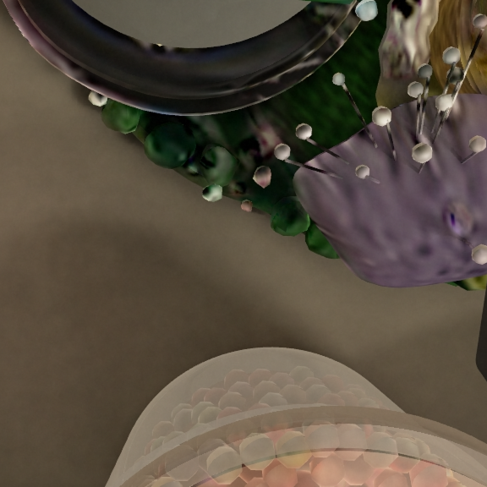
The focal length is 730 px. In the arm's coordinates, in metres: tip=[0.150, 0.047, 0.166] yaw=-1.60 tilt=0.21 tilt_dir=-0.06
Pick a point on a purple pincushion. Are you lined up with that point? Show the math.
Purple pincushion: at (376, 187)
Where the gripper would land: (190, 181)
Error right in the image ≈ 0.037 m
Error up in the image ≈ 0.002 m
Image right, in the arm's axes = (cos(yaw), sin(yaw)) = (cos(-1.60), sin(-1.60)) = (-0.029, -1.000)
Image up, in the arm's axes = (-sin(yaw), cos(yaw)) = (1.000, -0.029)
Move = error right × image right + error up × image up = 0.037 × (-0.029, -1.000) + 0.002 × (1.000, -0.029) = (0.001, -0.037) m
Target = tip + move = (0.150, 0.047) + (0.001, -0.037) = (0.151, 0.010) m
Distance to move = √(0.001² + (-0.037)²) = 0.037 m
Lined up (within 0.02 m)? 0.037 ≥ 0.02, so no
